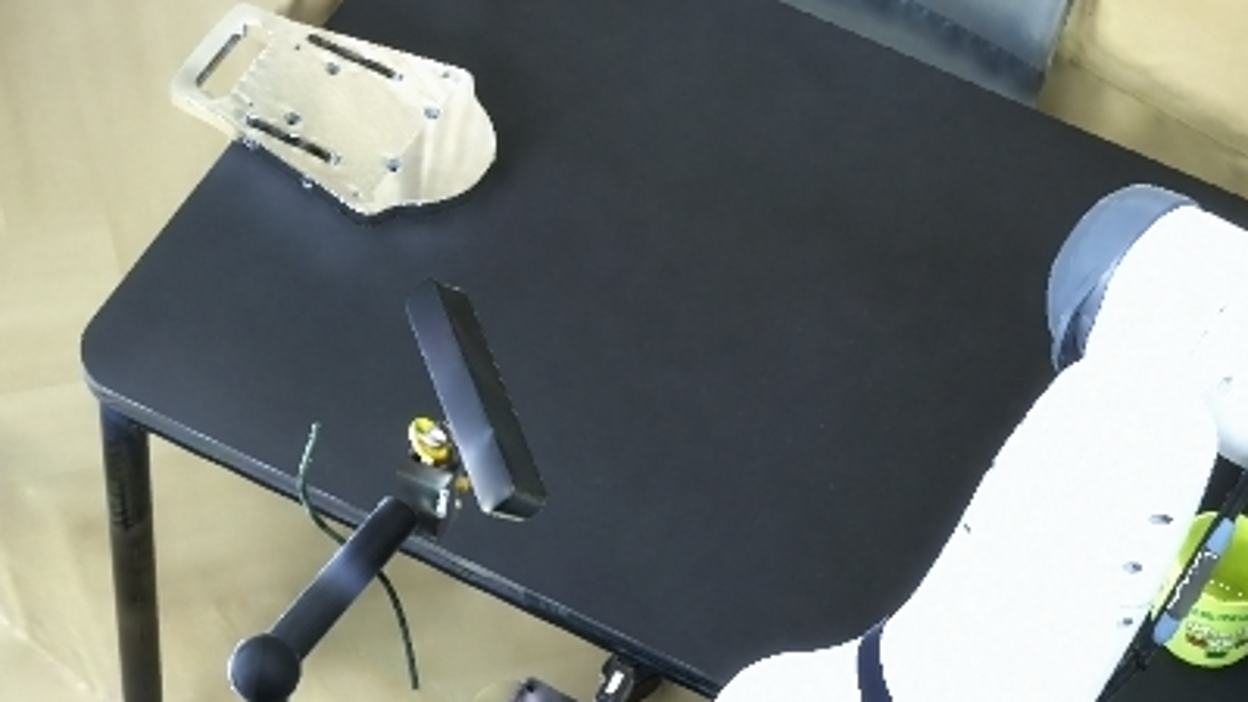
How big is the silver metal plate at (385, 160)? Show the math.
Physical size ≈ 29.2 cm
Opposite edges: (175, 75), (490, 171)
Size in pixels = sqrt((490 - 175)^2 + (171 - 75)^2) = 329 px
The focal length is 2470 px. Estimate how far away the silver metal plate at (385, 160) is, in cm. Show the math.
Distance = focal length * physical size / size in pixels = 2470 * 29.2 / 329 = 219.2 cm
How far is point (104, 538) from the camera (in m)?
2.755
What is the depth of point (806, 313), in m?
2.123
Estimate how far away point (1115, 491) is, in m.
1.264
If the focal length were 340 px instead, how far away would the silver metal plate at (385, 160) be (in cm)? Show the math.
Distance = focal length * physical size / size in pixels = 340 * 29.2 / 329 = 30.2 cm
